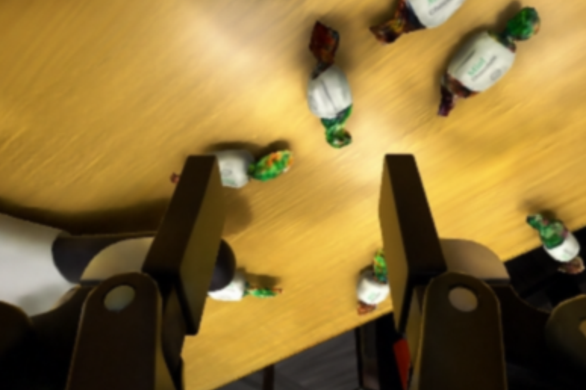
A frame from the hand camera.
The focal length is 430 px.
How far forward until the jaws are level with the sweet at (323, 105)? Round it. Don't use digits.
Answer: eight centimetres
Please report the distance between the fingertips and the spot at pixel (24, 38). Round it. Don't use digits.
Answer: sixteen centimetres
